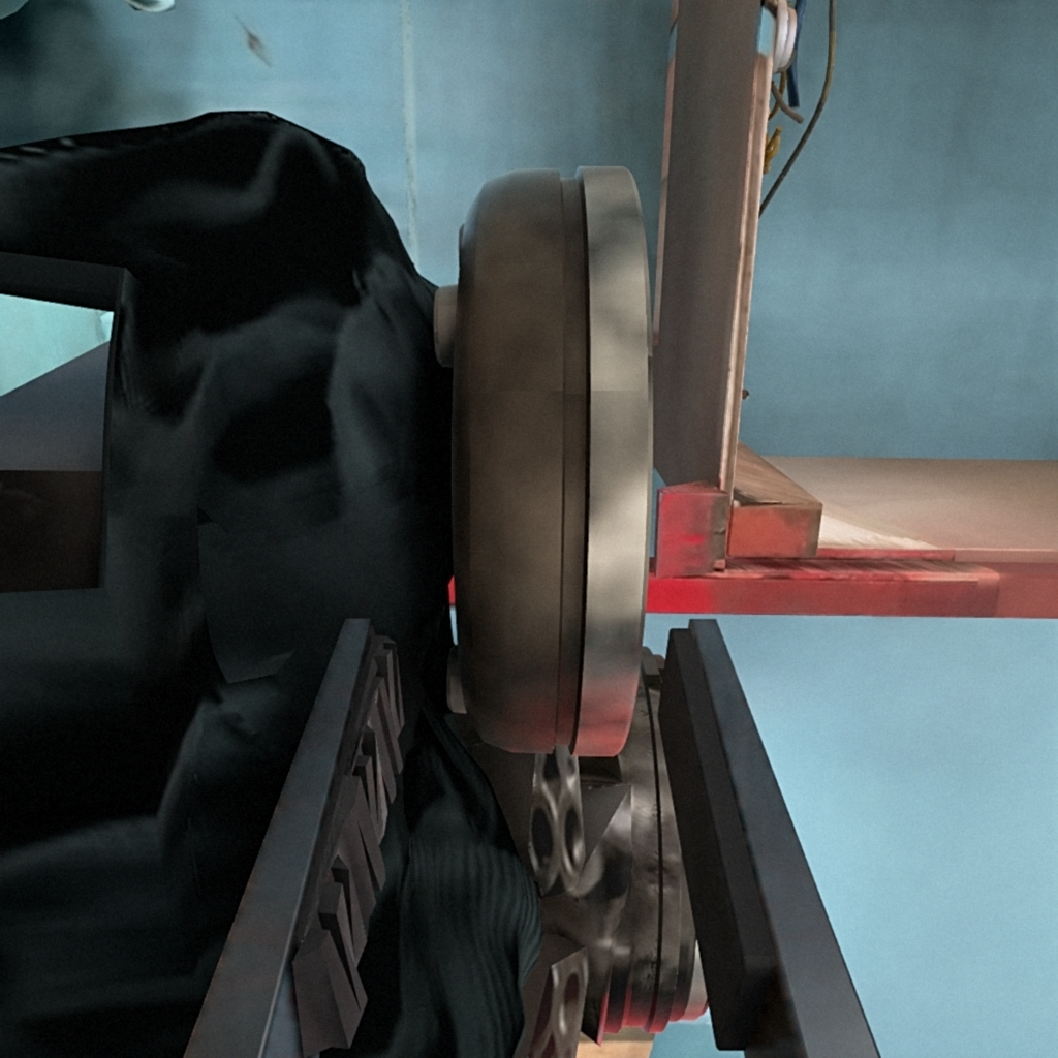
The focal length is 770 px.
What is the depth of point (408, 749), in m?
0.16
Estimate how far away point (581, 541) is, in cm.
11.5
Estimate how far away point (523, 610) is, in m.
0.12
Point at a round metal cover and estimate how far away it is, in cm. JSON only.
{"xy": [509, 330], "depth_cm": 11.3}
